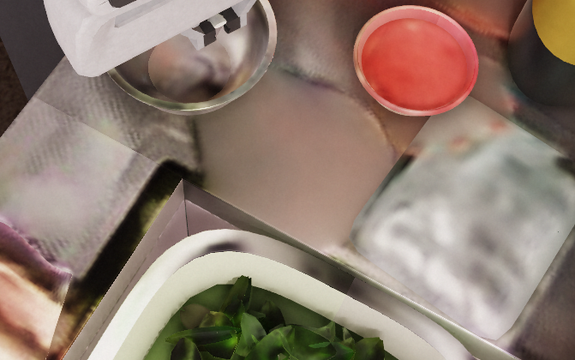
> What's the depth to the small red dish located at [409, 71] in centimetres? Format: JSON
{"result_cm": 63.2}
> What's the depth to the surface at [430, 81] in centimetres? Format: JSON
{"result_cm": 63.1}
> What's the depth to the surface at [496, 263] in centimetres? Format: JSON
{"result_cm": 59.1}
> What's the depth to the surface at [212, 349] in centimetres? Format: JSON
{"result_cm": 60.0}
